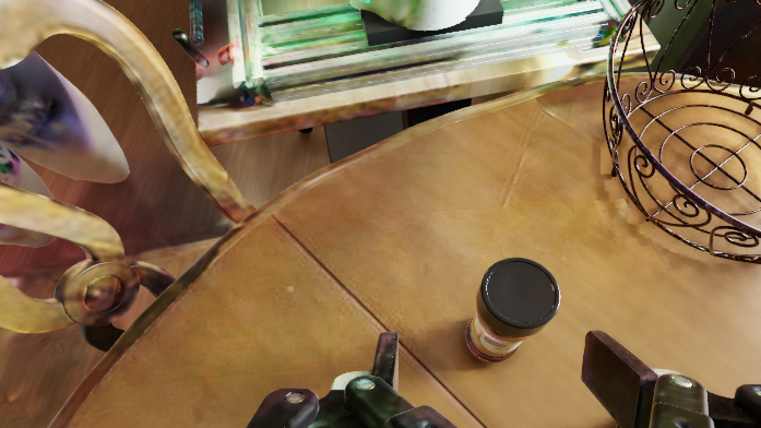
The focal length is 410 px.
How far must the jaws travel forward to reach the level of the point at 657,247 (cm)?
22.7 cm.
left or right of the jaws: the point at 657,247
Right.
